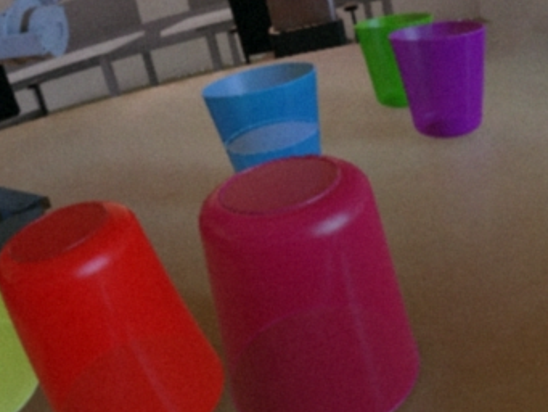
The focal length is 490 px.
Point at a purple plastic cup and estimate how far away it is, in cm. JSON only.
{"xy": [436, 87], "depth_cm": 34.5}
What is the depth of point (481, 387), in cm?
15.8
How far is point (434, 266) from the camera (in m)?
0.232
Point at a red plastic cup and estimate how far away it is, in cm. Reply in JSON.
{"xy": [82, 266], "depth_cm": 14.2}
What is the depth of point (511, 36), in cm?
67.2
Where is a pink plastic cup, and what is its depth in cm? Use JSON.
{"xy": [322, 284], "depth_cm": 13.7}
